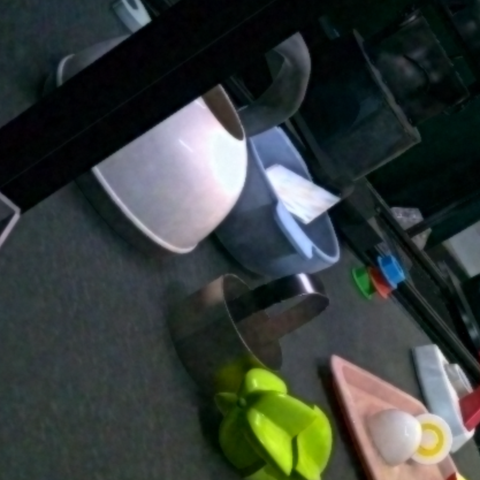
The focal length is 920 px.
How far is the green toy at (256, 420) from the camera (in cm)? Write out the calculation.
Actual size ≈ 4.2 cm
Endpoints: (226, 392), (292, 455)
Size in pixels = √((292 - 226)² + (455 - 392)²) = 91 px
Depth = focal length × actual size / size in pixels = 920 × 4.2 / 91 = 42.5 cm
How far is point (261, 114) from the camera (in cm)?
51.6
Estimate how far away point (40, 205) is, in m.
0.414
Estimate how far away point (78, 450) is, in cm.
33.9
